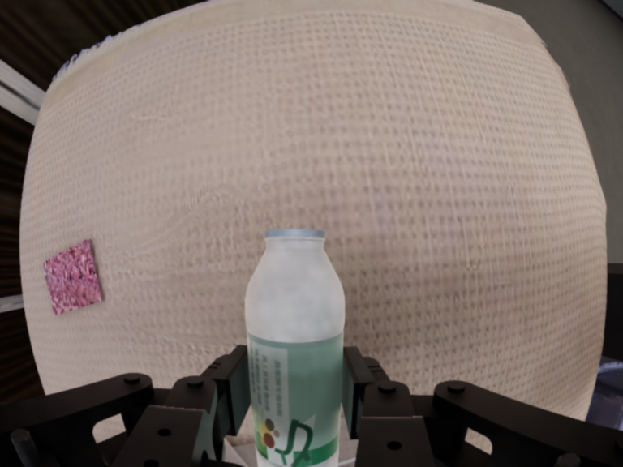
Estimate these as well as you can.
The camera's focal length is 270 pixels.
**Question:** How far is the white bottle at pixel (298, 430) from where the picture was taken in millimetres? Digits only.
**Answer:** 74

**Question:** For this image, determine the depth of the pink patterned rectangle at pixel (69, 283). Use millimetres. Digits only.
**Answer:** 178

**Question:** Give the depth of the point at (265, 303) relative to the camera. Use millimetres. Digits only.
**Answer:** 79

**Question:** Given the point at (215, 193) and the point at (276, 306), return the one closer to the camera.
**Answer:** point at (276, 306)

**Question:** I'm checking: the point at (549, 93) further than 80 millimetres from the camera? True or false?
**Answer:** True

